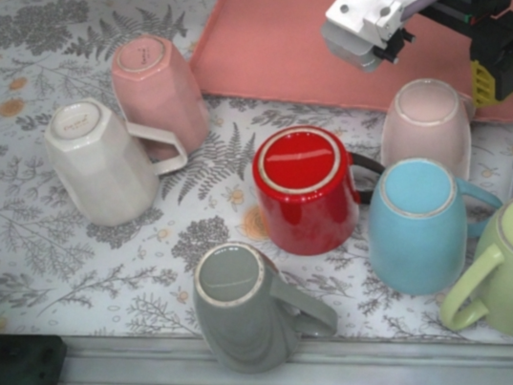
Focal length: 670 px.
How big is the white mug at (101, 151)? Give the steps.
Actual size ≈ 12.6 cm
Edge pixels: (54, 113), (155, 196)
Size in pixels = √((155 - 54)² + (196 - 113)²) = 131 px
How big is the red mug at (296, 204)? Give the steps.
Actual size ≈ 11.4 cm
Edge pixels: (273, 243), (338, 137)
Size in pixels = √((338 - 273)² + (243 - 137)²) = 124 px
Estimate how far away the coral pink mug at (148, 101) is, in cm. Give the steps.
Actual size ≈ 7.8 cm
Edge pixels: (122, 113), (195, 81)
Size in pixels = √((195 - 122)² + (113 - 81)²) = 80 px
Depth = focal length × actual size / size in pixels = 670 × 7.8 / 80 = 65.3 cm
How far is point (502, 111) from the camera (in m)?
0.66
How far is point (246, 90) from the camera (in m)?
0.73
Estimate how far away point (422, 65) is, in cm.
71.3
